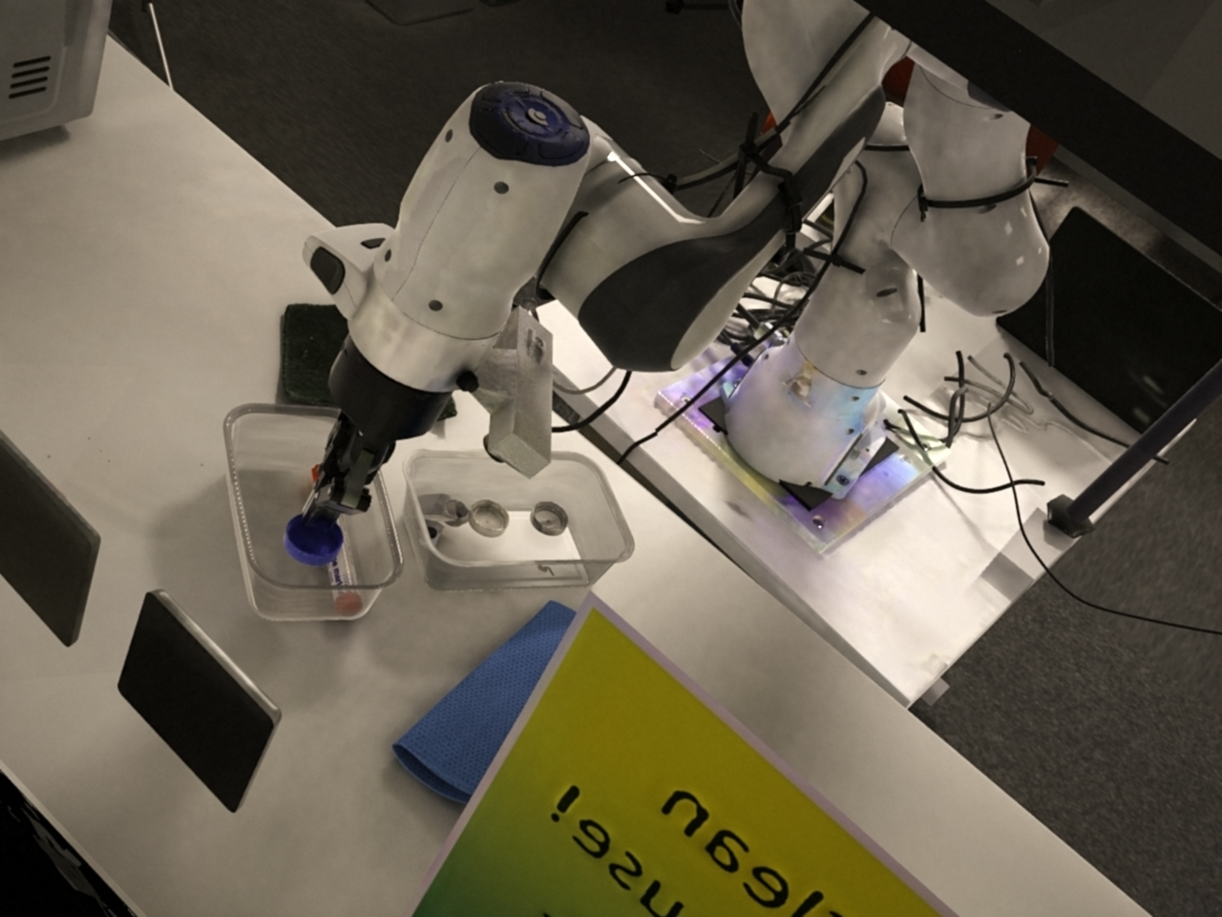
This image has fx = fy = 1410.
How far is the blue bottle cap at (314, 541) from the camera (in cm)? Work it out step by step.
True size ≈ 3.8 cm
Edge pixels: (285, 533), (340, 549)
Size in pixels = √((340 − 285)² + (549 − 533)²) = 57 px
Distance = focal length × true size ÷ size in pixels = 1410 × 3.8 ÷ 57 = 94.0 cm
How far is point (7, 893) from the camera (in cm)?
89.1
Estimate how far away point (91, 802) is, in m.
0.835
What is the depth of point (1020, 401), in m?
1.878
